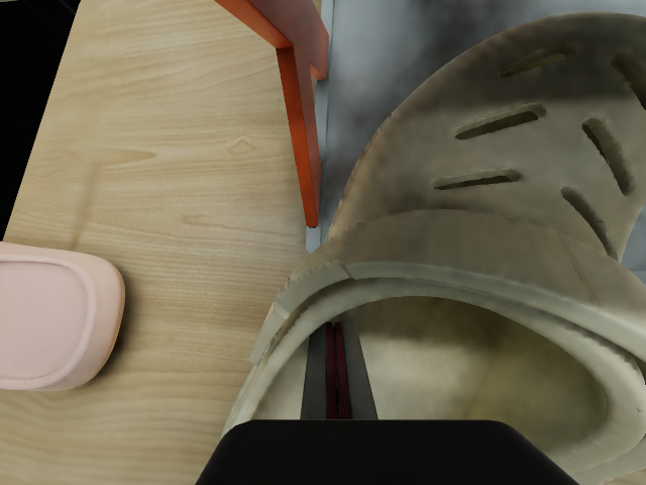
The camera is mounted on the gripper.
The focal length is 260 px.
Find the distance between the surface at (18, 229) and the camera. [cm] Reply in plain English.
=> Estimated at 21.6 cm.
What's the depth of the surface at (388, 190) in this frame? [cm] Reply in plain English.
=> Roughly 8.7 cm from the viewpoint.
Camera-wise, the surface at (356, 415) or the surface at (487, 359), which is closer? Reply in plain English.
=> The surface at (356, 415), by the look of it.
which is deeper the surface at (231, 374) or the surface at (297, 151)
Reply in plain English.
=> the surface at (231, 374)
Depth of the surface at (332, 168) from the viewer? [cm] Reply in plain English.
=> It's roughly 17.1 cm from the lens.
I'm wondering how far the surface at (231, 374) is from the surface at (487, 359). [cm] Reply in plain English.
=> 14.2 cm
